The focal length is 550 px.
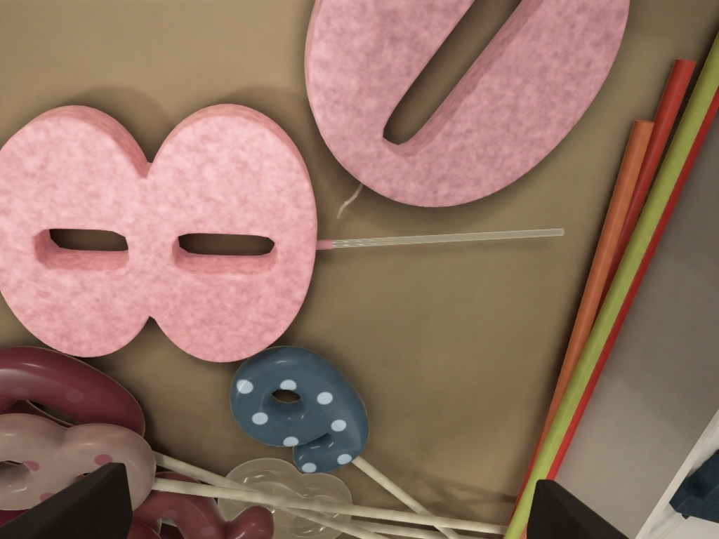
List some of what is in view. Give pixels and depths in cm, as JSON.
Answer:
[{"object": "small blue dotted candle", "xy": [330, 419], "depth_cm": 16.6}, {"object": "long thin orange candle", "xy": [625, 189], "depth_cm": 14.9}, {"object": "long thin yellow-green candle", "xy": [564, 416], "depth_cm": 17.7}, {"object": "pale pink dotted number candle", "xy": [56, 456], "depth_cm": 14.0}, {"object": "light pink number candle", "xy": [252, 158], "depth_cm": 12.2}]

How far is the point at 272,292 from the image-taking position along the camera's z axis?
14.0 cm

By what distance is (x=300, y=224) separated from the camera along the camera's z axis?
5.18 inches

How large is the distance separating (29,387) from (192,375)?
0.04 metres

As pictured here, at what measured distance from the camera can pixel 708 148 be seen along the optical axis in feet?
0.48

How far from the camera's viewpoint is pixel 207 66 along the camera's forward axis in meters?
0.12

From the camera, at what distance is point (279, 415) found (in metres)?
0.16

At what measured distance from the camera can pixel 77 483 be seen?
90 millimetres

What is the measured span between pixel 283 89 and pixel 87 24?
4.2 cm

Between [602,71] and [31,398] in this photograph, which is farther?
[31,398]

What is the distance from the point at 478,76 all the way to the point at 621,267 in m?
0.07

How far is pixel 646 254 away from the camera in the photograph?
0.16m

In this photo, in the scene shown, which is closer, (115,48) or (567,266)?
(115,48)

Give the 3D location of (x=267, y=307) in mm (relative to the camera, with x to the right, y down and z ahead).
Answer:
(-24, 10, 142)

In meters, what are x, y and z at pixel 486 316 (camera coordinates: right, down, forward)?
(0.039, 0.014, 0.170)

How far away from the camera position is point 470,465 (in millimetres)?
205

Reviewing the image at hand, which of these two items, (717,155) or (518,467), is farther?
(518,467)

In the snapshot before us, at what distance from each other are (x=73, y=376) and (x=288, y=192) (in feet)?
0.25
